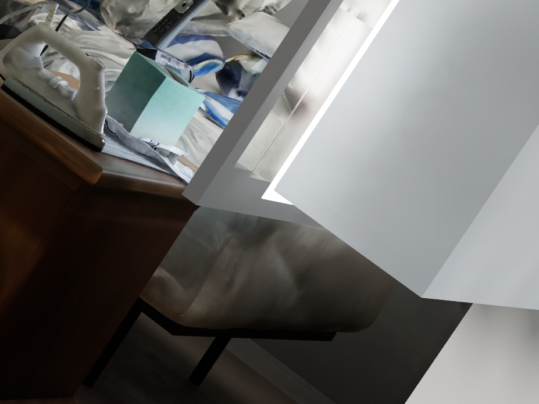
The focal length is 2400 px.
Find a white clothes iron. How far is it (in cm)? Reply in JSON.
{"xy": [39, 86], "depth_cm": 407.5}
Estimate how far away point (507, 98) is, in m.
3.965
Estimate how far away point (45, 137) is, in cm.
400.8
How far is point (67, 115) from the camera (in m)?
4.052
